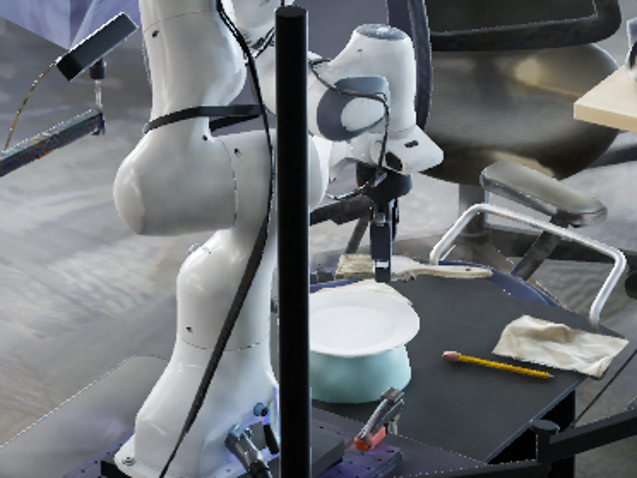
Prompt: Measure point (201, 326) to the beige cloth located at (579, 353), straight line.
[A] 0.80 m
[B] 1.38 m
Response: A

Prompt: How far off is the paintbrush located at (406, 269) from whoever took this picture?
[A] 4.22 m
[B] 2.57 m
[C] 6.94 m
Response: A

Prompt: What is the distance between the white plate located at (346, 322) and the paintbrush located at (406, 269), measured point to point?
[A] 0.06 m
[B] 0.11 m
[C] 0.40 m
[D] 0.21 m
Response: B

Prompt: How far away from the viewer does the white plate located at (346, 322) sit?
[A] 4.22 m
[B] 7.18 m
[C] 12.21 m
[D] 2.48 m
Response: A

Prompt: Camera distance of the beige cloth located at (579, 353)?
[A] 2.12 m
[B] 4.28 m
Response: B

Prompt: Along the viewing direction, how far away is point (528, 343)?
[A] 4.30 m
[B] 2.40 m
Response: A

